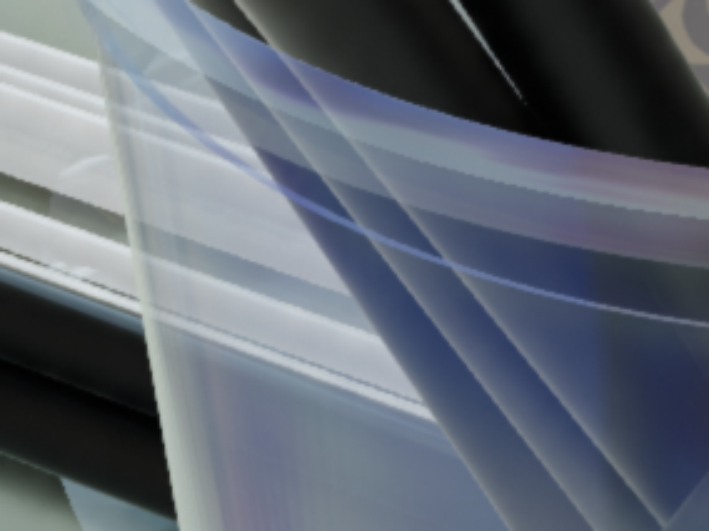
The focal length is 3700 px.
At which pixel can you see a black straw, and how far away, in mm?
[88,362], 453 mm

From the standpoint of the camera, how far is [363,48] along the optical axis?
9.49 inches

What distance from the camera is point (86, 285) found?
1.589 ft

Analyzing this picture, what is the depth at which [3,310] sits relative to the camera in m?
0.458

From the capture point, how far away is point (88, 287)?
0.484 meters

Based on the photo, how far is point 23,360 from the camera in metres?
0.459

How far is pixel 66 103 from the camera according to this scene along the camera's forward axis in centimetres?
52.0

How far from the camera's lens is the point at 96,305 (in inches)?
17.95
